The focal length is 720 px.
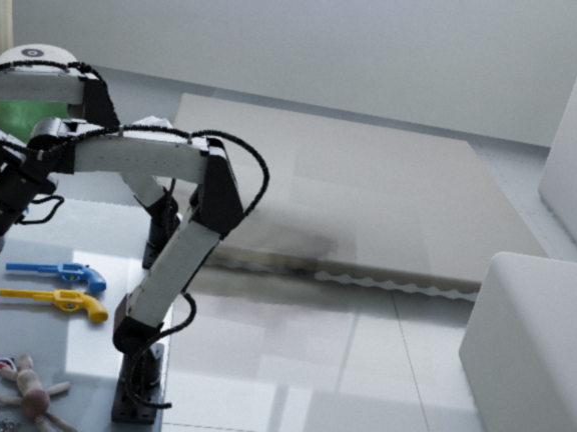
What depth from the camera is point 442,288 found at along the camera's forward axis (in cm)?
240.7

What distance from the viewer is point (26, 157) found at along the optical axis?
0.984 metres

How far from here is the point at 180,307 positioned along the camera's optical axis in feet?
7.183

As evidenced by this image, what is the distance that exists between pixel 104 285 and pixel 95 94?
38.6 centimetres

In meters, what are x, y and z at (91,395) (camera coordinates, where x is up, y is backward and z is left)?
(-0.297, -1.205, 0.325)

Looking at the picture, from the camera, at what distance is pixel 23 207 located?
103.3 cm

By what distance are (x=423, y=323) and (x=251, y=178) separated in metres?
0.897

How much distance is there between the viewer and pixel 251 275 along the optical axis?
2428 millimetres

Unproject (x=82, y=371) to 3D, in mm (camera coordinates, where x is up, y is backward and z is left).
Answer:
(-267, -1253, 353)

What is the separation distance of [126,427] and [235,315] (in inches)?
41.48

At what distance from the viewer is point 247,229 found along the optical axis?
2440 mm

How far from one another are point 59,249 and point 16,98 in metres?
0.415

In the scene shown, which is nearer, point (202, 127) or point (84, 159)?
point (84, 159)

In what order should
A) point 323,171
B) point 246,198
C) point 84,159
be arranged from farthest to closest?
point 323,171, point 246,198, point 84,159

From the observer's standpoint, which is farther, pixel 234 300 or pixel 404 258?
pixel 404 258

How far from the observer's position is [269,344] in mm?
2106

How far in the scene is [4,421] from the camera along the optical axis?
3.663 feet
